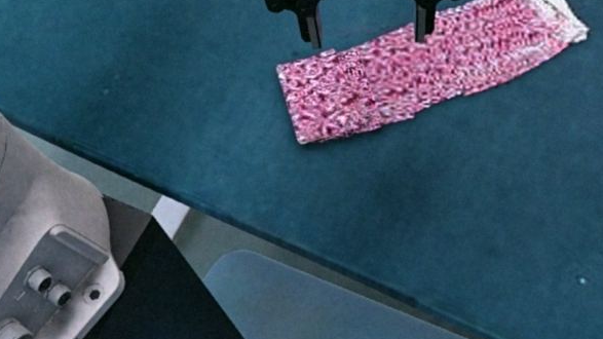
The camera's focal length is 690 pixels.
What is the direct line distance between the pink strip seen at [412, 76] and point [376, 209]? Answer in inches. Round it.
5 inches
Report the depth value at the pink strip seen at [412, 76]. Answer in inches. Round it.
24 inches
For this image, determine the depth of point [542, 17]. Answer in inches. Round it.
25 inches
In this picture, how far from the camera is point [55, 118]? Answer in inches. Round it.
25 inches
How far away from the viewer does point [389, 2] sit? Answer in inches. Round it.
26 inches
